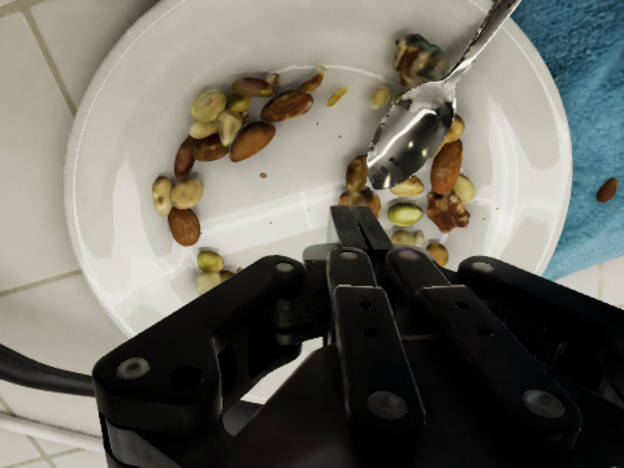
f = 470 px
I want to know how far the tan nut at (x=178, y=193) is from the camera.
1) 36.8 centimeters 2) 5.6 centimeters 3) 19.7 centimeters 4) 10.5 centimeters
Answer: 3
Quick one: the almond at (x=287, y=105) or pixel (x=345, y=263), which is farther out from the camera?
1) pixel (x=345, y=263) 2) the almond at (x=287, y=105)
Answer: 2
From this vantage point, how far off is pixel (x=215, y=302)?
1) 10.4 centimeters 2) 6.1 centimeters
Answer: 1
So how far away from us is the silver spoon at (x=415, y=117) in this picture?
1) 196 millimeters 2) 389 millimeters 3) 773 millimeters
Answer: 1
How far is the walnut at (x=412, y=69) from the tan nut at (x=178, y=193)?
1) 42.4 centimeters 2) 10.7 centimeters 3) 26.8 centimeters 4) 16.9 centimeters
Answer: 2
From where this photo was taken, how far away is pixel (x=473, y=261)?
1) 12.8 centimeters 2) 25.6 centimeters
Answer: 1
